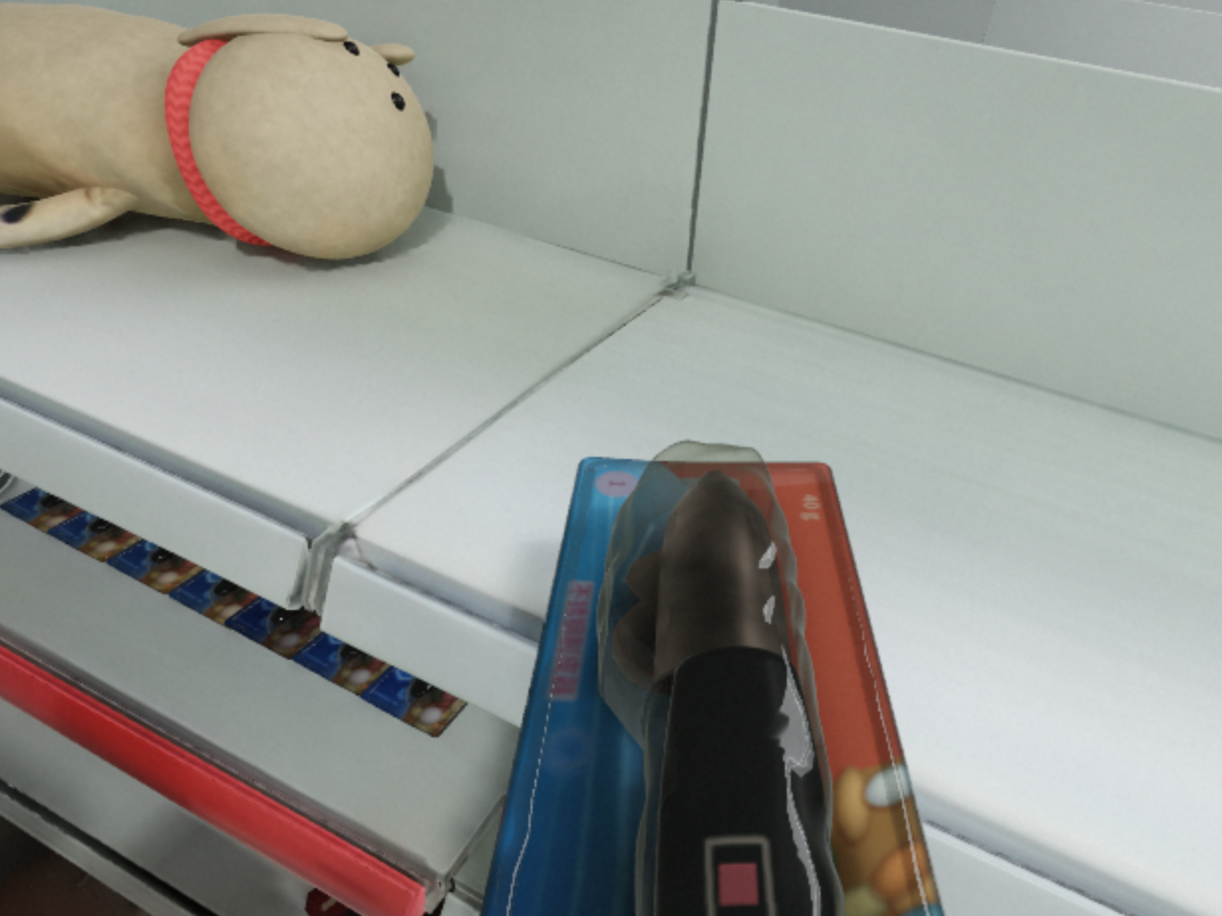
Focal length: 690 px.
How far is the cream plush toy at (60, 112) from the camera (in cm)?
38.0
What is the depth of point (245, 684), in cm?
53.3
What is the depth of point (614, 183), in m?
0.442
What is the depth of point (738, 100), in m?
0.384
